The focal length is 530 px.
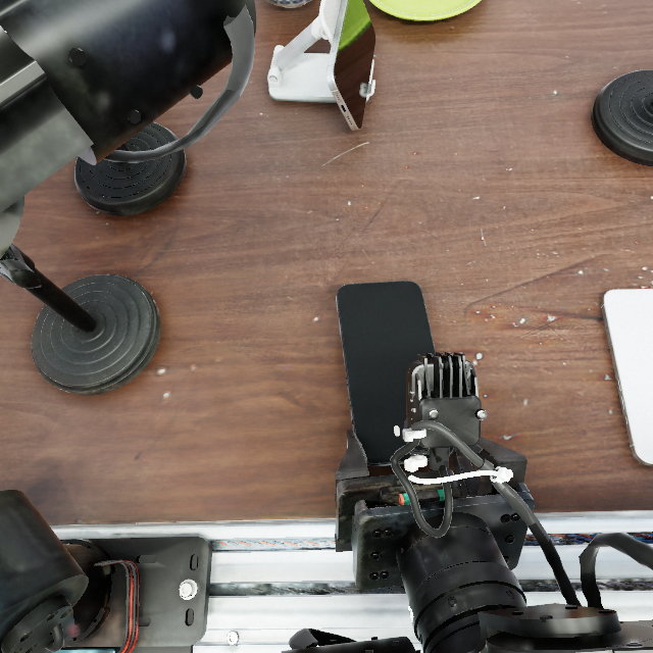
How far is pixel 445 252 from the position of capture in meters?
0.49

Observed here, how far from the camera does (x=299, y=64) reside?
0.58 metres

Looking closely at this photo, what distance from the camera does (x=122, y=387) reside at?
1.505 feet

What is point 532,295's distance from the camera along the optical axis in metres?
0.47

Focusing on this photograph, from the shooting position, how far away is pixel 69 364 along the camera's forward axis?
449mm

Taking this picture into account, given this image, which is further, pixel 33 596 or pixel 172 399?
pixel 172 399

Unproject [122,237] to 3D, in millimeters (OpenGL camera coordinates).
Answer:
(-200, 88, -521)

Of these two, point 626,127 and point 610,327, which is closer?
point 610,327

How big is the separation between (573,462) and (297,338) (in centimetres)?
24.2

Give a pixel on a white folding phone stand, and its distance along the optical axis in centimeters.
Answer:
(296, 74), 57.7 centimeters

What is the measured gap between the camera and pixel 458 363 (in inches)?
10.96

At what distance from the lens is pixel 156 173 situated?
0.53 m

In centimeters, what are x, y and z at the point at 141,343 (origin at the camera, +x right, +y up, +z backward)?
(-15.8, -1.4, -45.4)

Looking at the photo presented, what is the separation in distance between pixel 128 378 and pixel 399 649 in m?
0.31

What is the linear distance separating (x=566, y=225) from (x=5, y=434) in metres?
0.53

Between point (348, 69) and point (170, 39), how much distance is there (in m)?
0.42

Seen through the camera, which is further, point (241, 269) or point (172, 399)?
point (241, 269)

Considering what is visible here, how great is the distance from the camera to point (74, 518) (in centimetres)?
41.8

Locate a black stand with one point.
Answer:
(71,356)
